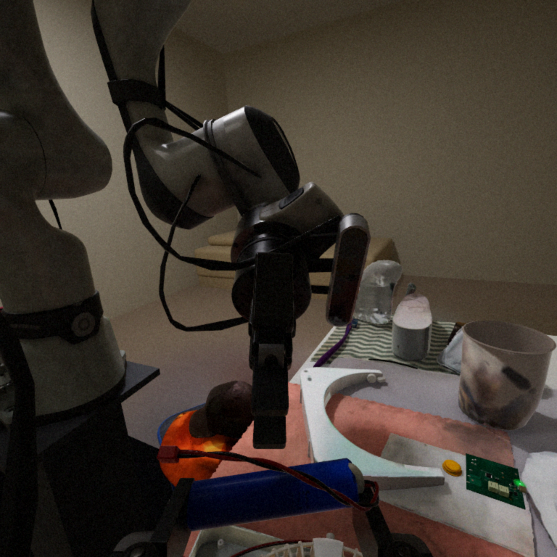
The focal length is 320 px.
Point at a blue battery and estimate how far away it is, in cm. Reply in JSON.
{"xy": [260, 503], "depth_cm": 13.6}
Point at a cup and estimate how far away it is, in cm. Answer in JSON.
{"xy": [508, 358], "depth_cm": 35.9}
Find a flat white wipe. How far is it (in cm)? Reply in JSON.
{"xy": [487, 511], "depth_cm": 29.4}
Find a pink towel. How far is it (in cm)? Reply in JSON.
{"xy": [350, 413], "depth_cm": 43.3}
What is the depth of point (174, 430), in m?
0.879
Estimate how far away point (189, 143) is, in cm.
34.8
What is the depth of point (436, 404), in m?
0.445
